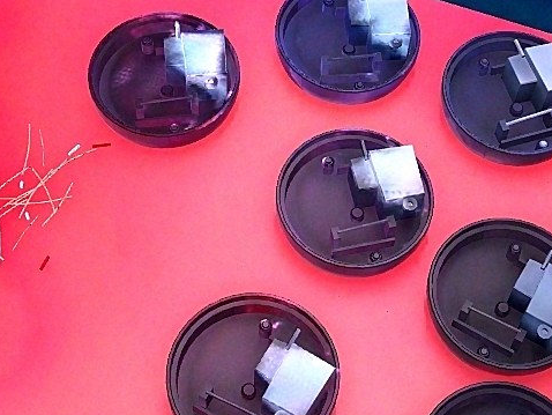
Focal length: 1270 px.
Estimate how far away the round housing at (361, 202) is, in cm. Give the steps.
Actual span: about 6.4 cm
Edges: (276, 202), (434, 202)
Apparent span = 434 - 276 = 158 px
Depth = focal length * actual span / apparent span = 1270 * 6.4 / 158 = 51.4 cm
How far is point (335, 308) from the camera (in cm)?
50.2
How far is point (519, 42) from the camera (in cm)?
56.5
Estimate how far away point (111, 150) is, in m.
0.53
